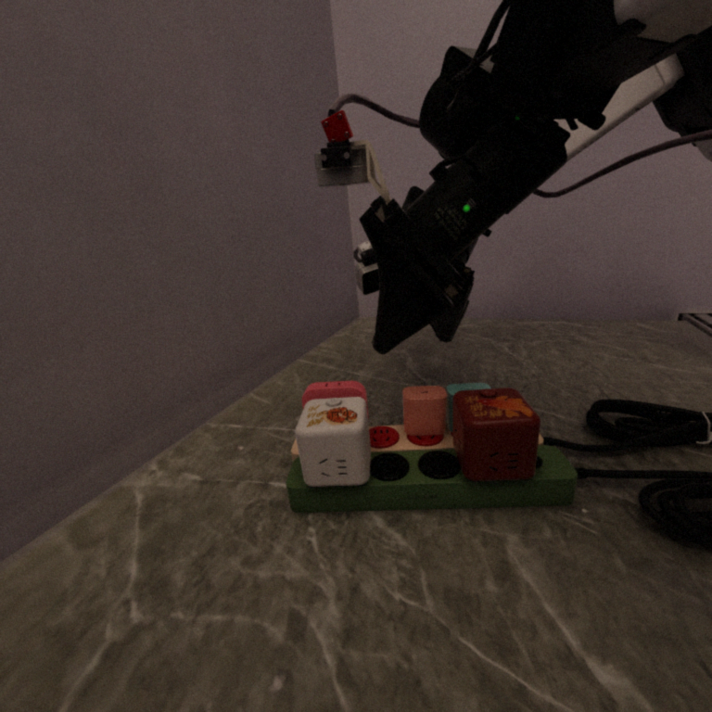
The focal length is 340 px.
Relative to the camera, the white cube plug at <321, 451> sits at a depth of 27.7 centimetres.
Relative to the camera, the salmon pink plug at <432, 401> sits at a depth of 33.2 centimetres.
Relative to the camera, the red cube plug at <504, 438> sits at a depth of 26.2 centimetres.
Relative to the camera, point <378, 490> sits at a depth of 29.6 centimetres.
Relative to the camera, point <671, 116> sits at a depth of 41.6 centimetres.
Relative to the camera, point <514, 219> sits at a depth of 77.8 centimetres.
Out of point <467, 33> and point <411, 629>, the one further from the camera is point <467, 33>.
